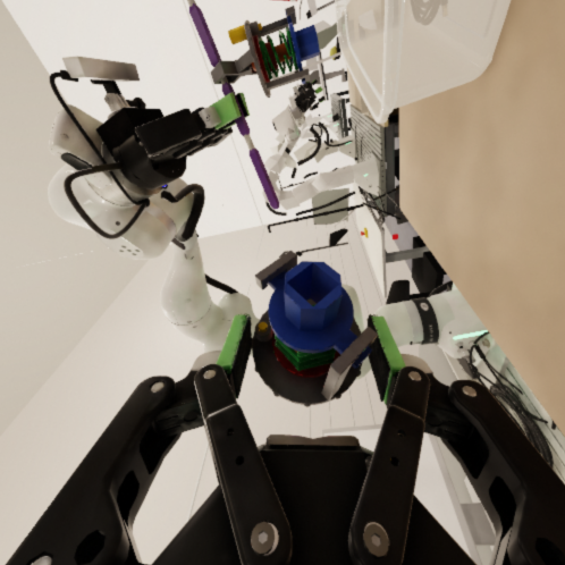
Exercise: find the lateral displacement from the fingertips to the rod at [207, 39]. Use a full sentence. The off-center distance of the rod at [207, 39] from the gripper centerline is 0.10 metres to the left.
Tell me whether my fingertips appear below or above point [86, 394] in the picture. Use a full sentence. In the picture, the fingertips are above point [86, 394].
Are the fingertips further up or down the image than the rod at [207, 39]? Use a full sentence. In the image, the fingertips appear further down.
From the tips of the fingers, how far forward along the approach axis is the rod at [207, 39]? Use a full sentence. The forward distance from the fingertips along the approach axis to the rod at [207, 39] is 0.20 metres.
